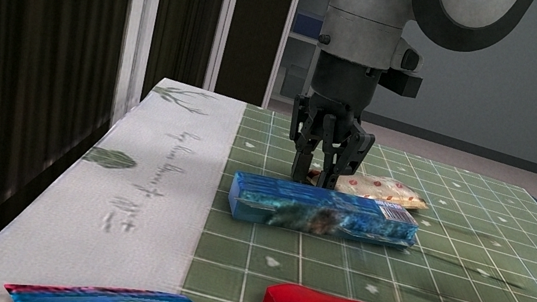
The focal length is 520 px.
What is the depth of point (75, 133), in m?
0.92
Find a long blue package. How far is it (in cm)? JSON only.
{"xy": [363, 223], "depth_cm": 57.0}
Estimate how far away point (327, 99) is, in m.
0.62
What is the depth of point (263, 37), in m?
1.72
